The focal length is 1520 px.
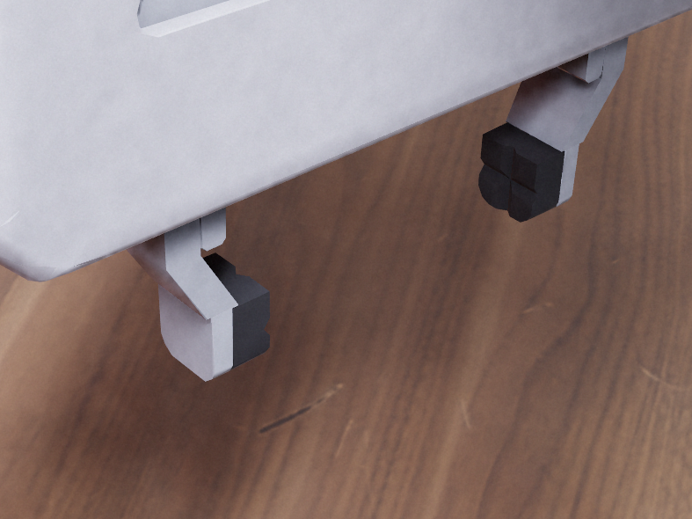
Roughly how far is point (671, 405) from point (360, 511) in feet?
0.424

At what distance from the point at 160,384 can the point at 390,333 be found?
92 millimetres

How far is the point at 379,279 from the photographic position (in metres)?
0.618

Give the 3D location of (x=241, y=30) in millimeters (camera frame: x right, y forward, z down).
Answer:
(-17, 254, -38)

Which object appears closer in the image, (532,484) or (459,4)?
(459,4)

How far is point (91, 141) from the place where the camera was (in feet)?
0.800

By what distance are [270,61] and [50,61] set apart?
44 millimetres

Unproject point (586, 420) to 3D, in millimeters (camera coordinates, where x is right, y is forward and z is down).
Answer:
(91, 570, 61)

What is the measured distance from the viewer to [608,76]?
1.139 ft

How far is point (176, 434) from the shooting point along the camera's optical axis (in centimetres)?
56.2

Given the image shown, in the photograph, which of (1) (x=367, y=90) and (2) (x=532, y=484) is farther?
(2) (x=532, y=484)

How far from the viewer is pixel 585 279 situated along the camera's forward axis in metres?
0.621

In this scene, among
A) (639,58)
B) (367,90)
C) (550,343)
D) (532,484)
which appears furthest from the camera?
(639,58)

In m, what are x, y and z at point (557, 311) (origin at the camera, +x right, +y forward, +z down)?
(0.085, 0.608, 0.021)

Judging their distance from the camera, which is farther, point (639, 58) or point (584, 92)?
point (639, 58)

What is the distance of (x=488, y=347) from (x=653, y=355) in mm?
65

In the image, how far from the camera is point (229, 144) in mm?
264

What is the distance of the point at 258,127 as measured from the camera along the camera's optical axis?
267 millimetres

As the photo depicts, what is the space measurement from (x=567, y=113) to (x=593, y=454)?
23.8 centimetres

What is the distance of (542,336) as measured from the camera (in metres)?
0.599

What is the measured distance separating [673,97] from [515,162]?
14.64 inches

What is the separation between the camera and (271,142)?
0.271 meters

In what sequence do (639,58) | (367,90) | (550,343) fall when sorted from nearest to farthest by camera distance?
(367,90) < (550,343) < (639,58)
